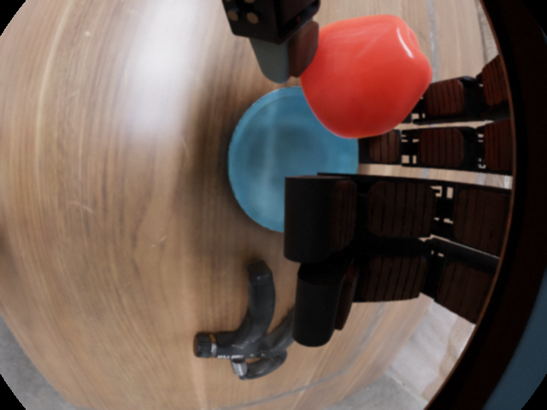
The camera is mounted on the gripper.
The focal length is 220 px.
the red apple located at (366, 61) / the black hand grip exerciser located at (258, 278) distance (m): 0.136
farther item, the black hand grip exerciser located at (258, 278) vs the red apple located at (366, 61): black hand grip exerciser
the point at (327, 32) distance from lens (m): 0.067
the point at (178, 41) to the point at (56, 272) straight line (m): 0.180
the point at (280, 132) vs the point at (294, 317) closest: point at (294, 317)
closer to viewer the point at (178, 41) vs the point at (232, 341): point at (178, 41)
